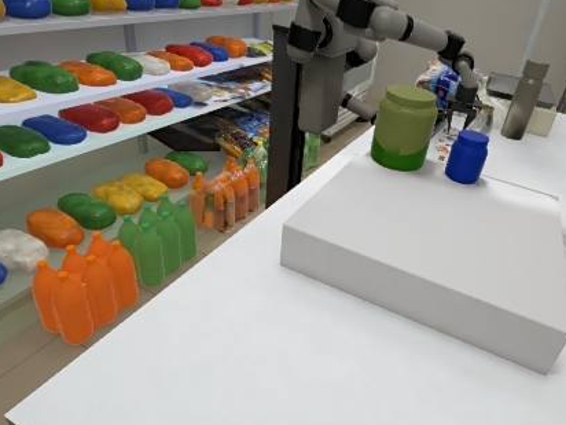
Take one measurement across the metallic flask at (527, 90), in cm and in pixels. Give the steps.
True size ≈ 25.4 cm
Edge pixels: (510, 138), (539, 59)
Apparent size = √((539 - 510)² + (138 - 59)²) = 84 px
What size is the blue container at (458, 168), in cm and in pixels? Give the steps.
True size ≈ 10.8 cm
Edge pixels: (458, 182), (476, 130)
Apparent size = √((476 - 458)² + (182 - 130)²) = 55 px
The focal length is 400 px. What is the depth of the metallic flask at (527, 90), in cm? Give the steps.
Depth = focal length · true size / apparent size = 400 · 25.4 / 84 = 121.0 cm
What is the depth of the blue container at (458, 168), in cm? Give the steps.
Depth = focal length · true size / apparent size = 400 · 10.8 / 55 = 78.5 cm
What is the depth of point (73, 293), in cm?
147.9
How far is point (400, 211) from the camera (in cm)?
69.6
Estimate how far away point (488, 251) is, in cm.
63.0
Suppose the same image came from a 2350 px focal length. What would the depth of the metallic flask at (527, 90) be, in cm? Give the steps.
Depth = focal length · true size / apparent size = 2350 · 25.4 / 84 = 710.6 cm
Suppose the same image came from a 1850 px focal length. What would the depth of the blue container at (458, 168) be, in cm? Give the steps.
Depth = focal length · true size / apparent size = 1850 · 10.8 / 55 = 363.3 cm
